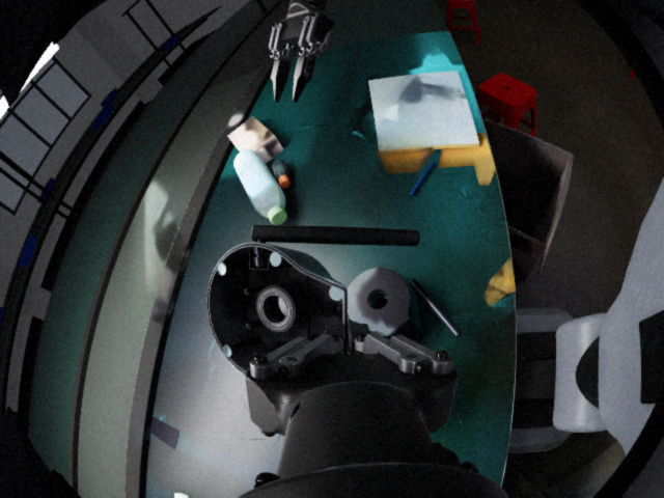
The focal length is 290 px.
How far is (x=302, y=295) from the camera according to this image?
273 millimetres

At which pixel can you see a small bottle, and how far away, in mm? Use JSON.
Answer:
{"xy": [277, 169], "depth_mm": 729}

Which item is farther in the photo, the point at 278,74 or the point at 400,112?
the point at 400,112

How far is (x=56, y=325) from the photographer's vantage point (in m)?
0.962

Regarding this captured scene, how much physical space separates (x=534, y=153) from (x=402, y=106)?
1.601 feet

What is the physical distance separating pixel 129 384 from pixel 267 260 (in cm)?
77.7

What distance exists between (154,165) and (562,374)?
1485 mm

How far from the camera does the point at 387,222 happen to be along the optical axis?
1.952 feet

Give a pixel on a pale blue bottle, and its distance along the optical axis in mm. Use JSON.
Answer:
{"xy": [263, 184], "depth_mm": 661}

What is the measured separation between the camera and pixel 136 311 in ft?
2.463

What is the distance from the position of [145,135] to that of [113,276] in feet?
3.279

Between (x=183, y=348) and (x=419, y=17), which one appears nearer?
(x=183, y=348)

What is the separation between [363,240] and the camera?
0.226m

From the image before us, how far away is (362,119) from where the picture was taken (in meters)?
0.768

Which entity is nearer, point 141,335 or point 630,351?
point 630,351

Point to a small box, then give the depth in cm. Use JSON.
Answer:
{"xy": [261, 144], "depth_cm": 77.0}

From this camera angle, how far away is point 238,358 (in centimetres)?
25.9

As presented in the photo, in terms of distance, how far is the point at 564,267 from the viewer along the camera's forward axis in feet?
3.378

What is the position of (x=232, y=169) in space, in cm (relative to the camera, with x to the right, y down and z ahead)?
(-31.8, -25.5, 86.7)

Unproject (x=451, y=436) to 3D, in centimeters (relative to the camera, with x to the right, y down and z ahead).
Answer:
(19.7, 30.7, 37.7)
